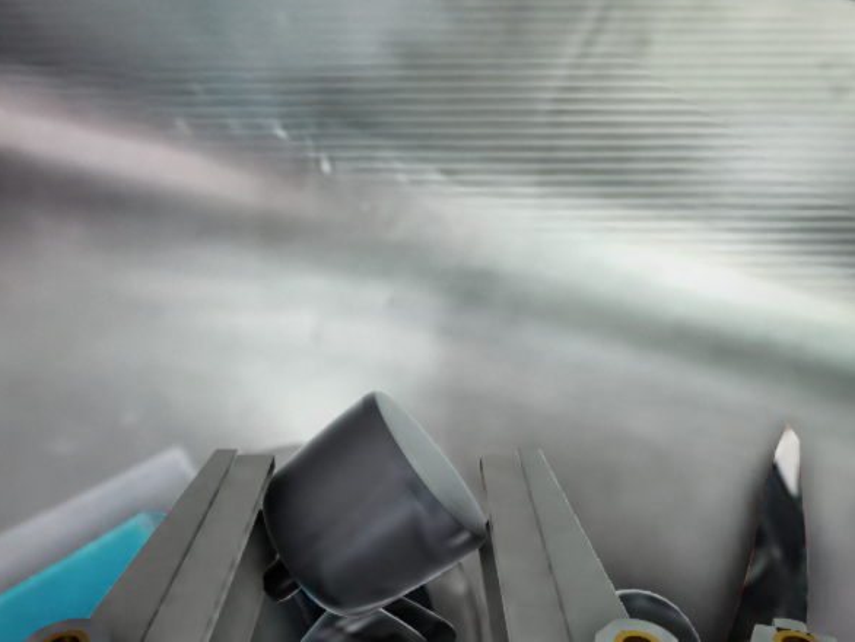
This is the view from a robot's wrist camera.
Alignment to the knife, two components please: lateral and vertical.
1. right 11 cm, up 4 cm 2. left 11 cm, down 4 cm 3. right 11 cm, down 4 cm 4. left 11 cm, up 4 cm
3. right 11 cm, down 4 cm
